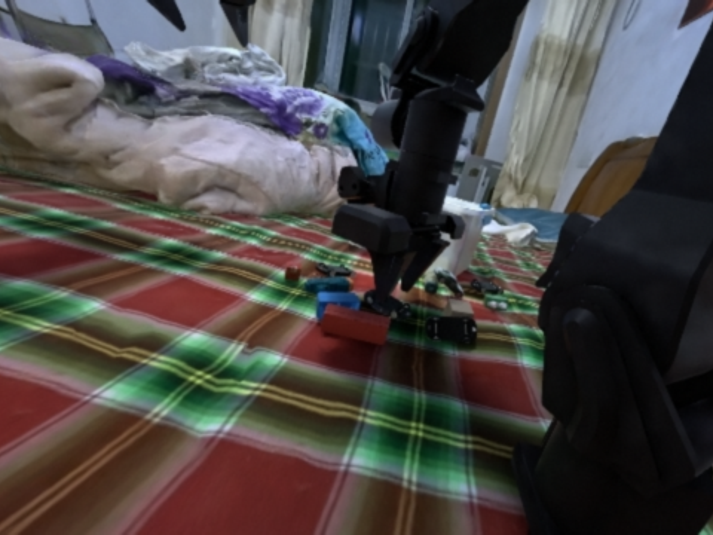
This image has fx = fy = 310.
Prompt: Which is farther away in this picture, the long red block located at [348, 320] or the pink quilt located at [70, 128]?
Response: The pink quilt

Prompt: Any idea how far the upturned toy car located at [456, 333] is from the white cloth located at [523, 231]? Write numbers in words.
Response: Eighty-six centimetres

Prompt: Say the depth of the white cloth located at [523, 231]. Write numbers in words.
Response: One hundred one centimetres

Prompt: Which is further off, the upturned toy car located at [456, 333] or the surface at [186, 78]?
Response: The surface at [186, 78]

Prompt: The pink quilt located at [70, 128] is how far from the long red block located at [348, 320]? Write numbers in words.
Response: Sixty-one centimetres

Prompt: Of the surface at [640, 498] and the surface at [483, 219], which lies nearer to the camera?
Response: The surface at [640, 498]

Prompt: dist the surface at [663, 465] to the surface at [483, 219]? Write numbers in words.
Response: Forty-five centimetres

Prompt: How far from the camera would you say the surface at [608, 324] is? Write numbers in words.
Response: Eleven centimetres

